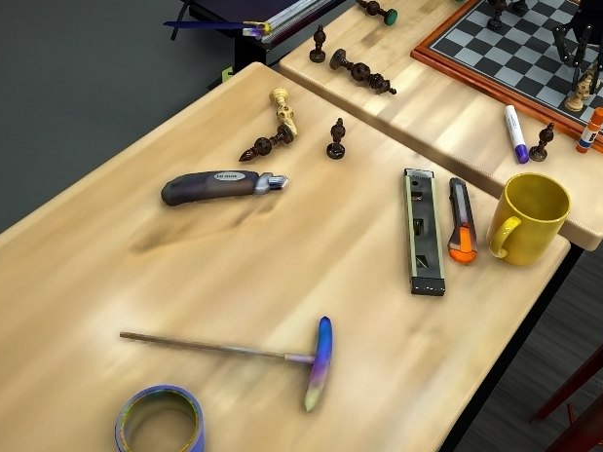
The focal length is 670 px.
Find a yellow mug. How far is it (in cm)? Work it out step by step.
Pixel: (515, 242)
Edges: (510, 264), (546, 176)
Size in the image = sqrt((546 - 510)^2 + (264 - 176)^2) = 95 px
Real size ≈ 12.7 cm
Distance from the camera = focal length * real size / size in the image = 670 * 12.7 / 95 = 89.6 cm
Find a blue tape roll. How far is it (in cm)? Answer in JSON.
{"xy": [155, 401], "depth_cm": 71.2}
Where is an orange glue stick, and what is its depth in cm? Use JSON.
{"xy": [589, 137], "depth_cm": 104.0}
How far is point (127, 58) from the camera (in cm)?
257.3
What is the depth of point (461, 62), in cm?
115.5
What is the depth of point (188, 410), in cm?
71.5
